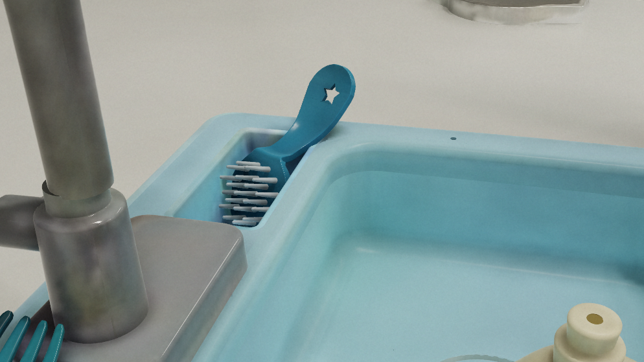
Q: Need to know how much deeper pixel (422, 57) is than pixel (606, 272). Give it in inches.
A: 16.3
Q: Need to know how much deeper pixel (447, 26) is than pixel (422, 322). Give it in inches.
A: 20.9
Q: Need to know how much deeper pixel (544, 190) is than pixel (161, 265). Give it in inches.
A: 4.0
